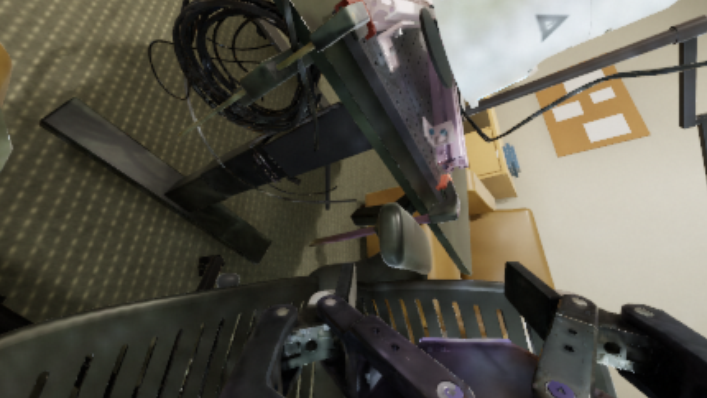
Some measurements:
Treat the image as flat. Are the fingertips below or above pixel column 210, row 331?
above
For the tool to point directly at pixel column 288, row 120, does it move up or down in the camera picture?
up
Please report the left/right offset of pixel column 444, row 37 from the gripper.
right by 5.1 cm
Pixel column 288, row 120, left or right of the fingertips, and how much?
left by 15.5 cm
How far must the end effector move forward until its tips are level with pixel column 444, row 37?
about 17.8 cm
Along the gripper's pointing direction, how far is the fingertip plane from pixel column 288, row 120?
about 21.5 cm
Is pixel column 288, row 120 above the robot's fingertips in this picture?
yes
